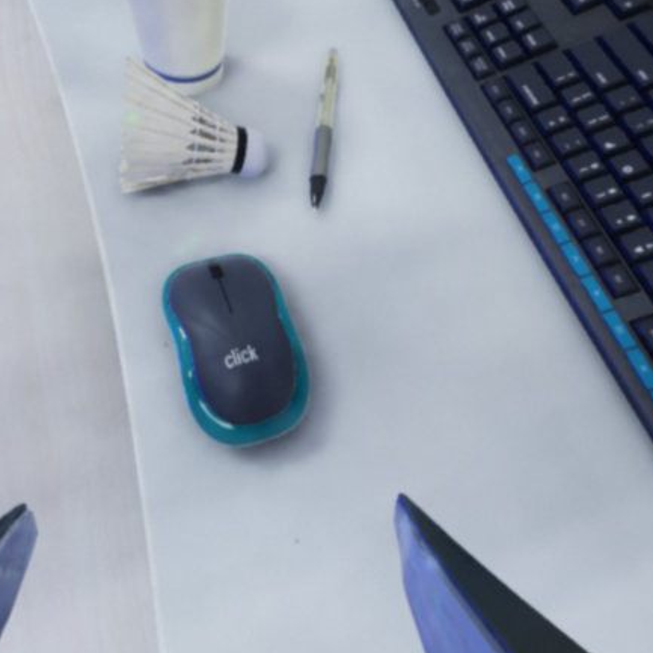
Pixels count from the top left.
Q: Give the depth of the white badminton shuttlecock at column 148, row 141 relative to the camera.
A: Approximately 181 mm.
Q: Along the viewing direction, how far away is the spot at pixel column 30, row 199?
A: Approximately 255 mm.
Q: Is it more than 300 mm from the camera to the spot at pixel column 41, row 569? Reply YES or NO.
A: NO.
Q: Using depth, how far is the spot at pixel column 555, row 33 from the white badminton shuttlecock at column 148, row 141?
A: Approximately 286 mm.
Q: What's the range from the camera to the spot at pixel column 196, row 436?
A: Approximately 177 mm.
